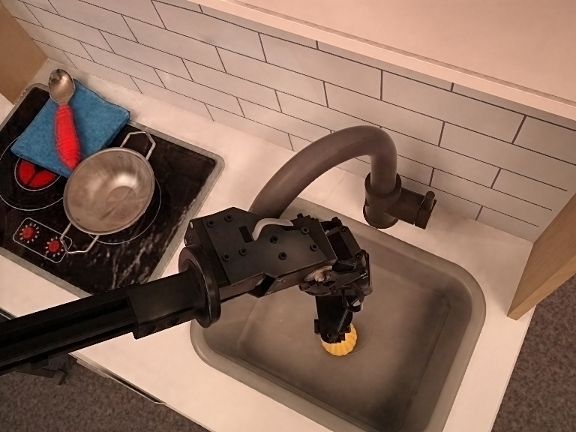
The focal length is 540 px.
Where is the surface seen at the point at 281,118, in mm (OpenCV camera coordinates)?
(-6, -93, 517)

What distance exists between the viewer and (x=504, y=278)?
0.49 meters

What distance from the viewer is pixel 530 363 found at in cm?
105.5

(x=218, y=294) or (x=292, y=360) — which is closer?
(x=218, y=294)

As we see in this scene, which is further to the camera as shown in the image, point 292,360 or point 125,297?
point 292,360

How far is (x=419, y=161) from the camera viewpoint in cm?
46.7

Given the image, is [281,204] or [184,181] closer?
[281,204]

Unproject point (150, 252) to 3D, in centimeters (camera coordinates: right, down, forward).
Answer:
(-14.0, 3.7, 55.0)

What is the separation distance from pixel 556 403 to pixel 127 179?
89.9cm

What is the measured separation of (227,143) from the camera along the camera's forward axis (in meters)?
0.59

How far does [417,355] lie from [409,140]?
0.23 m

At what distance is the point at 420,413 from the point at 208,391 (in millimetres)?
192

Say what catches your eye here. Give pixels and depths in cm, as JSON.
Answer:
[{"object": "silver wok", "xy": [111, 178], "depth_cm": 58.4}, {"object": "red spoon", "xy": [57, 88], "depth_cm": 63.4}, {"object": "tap lever", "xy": [427, 208], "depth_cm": 47.0}, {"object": "tap spout", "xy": [348, 139], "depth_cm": 36.0}]

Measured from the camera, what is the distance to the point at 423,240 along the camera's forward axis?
0.52 m

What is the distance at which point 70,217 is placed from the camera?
0.54 metres

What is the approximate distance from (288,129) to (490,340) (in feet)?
0.88

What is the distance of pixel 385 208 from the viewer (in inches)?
19.18

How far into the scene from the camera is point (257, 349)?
56.5 cm
